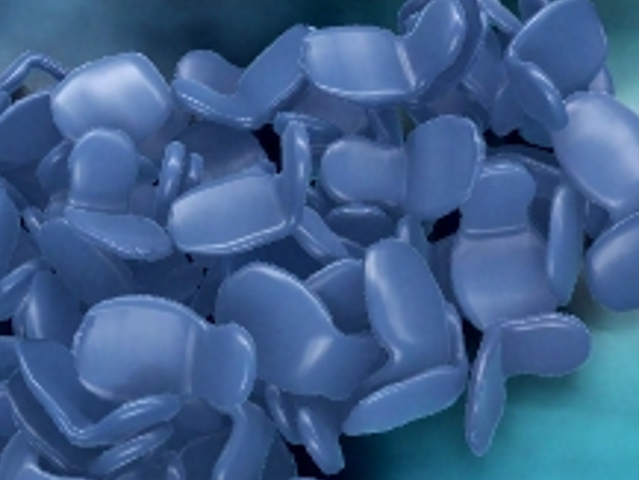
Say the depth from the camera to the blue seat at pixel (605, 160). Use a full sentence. From the viewpoint of this photo, the blue seat at pixel (605, 160) is 0.633 metres away.
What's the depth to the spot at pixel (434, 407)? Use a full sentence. The camera sees the spot at pixel (434, 407) at a depth of 0.619 metres.
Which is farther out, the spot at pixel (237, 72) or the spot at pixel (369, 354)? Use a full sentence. Of the pair the spot at pixel (237, 72) and the spot at pixel (369, 354), the one farther out is the spot at pixel (237, 72).
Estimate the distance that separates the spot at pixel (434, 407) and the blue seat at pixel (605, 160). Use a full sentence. Between the spot at pixel (434, 407) and the blue seat at pixel (605, 160), the distance is 0.111 metres.
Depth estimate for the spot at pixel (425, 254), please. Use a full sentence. The spot at pixel (425, 254) has a depth from the camera of 0.646 metres.
